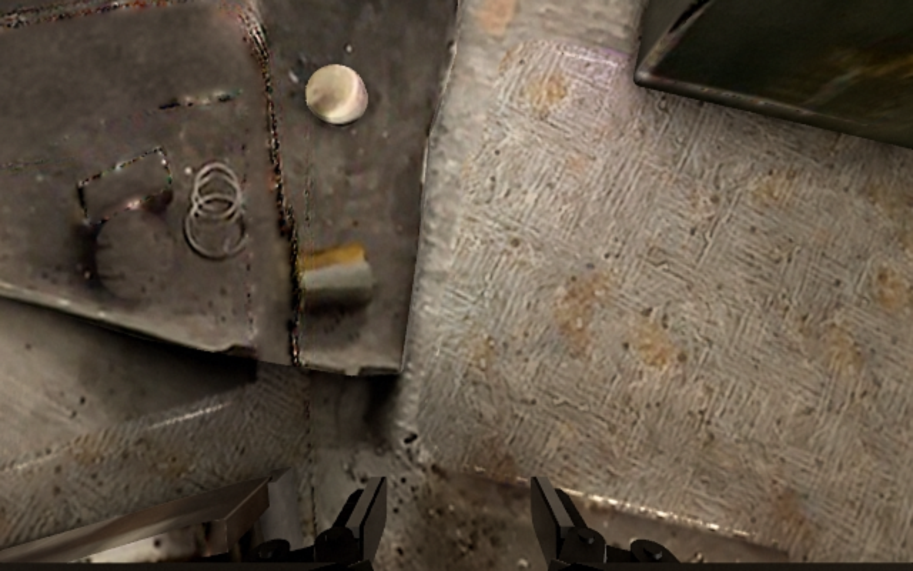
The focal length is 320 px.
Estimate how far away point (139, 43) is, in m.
0.23
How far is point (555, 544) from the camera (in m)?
0.11
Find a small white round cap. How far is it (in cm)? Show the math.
Position in the image: (344, 103)
Endpoints: (322, 67), (350, 124)
Size in pixels = √((350 - 322)² + (124 - 67)²) = 64 px
Actual size ≈ 4.1 cm
Depth = focal length × actual size / size in pixels = 320 × 4.1 / 64 = 20.5 cm
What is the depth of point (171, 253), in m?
0.22
